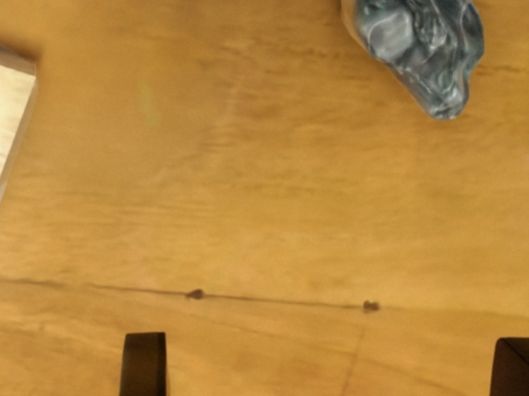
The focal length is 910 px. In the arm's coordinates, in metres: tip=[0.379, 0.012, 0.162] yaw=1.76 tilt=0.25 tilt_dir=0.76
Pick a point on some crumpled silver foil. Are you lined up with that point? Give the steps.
Crumpled silver foil: at (405, 34)
Spot straight below the gripper: (189, 98)
Error right in the picture ≈ 0.054 m
Error up in the picture ≈ 0.029 m
Picture right, in the arm's axes = (cos(yaw), sin(yaw)) = (cos(1.76), sin(1.76)) = (-0.188, 0.982)
Picture up, in the arm's axes = (-sin(yaw), cos(yaw)) = (-0.982, -0.188)
Move = error right × picture right + error up × picture up = 0.054 × (-0.188, 0.982) + 0.029 × (-0.982, -0.188) = (-0.039, 0.048) m
Target = tip + move = (0.379, 0.012) + (-0.039, 0.048) = (0.340, 0.060) m
Length of the move = √((-0.039)² + 0.048²) = 0.062 m
Lined up (within 0.02 m)? 0.062 ≥ 0.02, so no
